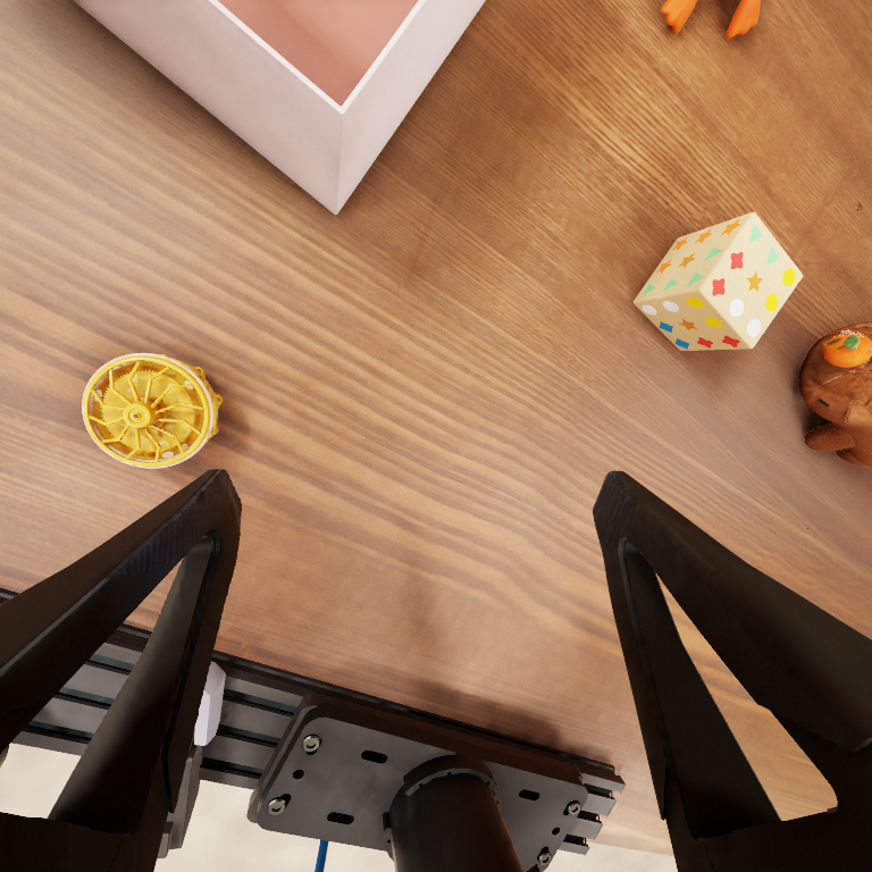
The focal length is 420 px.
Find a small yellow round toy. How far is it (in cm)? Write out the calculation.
Position in the image: (117, 407)
Edges: (143, 467), (158, 354)
Span in the image = sqrt((158 - 143)**2 + (467 - 354)**2) = 114 px
Physical span ~ 5.0 cm
Distance from the camera = focal length * physical span / span in the image = 420 * 5.0 / 114 = 18.4 cm
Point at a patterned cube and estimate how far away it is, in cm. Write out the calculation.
Position in the image: (734, 296)
Edges: (670, 248), (772, 320)
Span in the image = sqrt((772 - 670)**2 + (320 - 248)**2) = 125 px
Physical span ~ 7.0 cm
Distance from the camera = focal length * physical span / span in the image = 420 * 7.0 / 125 = 23.5 cm
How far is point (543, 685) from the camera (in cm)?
29.6
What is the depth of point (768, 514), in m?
0.321
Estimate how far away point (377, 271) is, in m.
0.222
